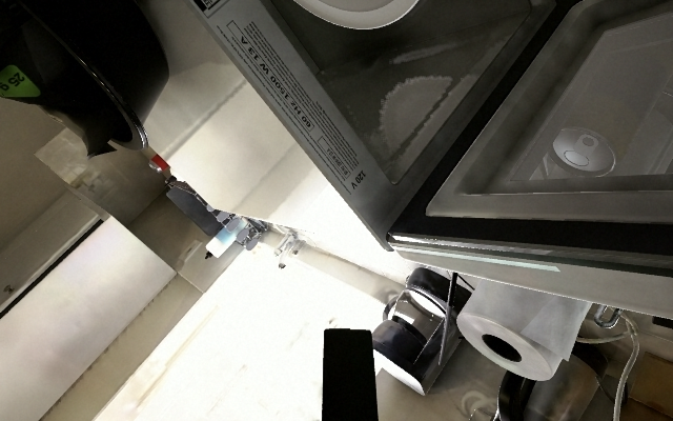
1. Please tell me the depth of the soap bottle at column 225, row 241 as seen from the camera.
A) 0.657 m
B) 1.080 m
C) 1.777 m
C
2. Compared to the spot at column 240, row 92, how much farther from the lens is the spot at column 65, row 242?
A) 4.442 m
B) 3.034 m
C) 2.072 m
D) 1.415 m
D
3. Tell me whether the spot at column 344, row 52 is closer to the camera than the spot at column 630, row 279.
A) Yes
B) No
B
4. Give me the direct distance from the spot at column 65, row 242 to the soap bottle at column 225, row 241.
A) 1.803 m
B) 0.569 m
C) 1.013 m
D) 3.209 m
B
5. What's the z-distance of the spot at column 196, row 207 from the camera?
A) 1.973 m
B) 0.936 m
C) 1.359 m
A
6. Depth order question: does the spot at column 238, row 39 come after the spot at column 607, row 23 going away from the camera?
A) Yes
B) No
B
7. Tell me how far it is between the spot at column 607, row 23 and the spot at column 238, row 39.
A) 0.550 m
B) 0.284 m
B
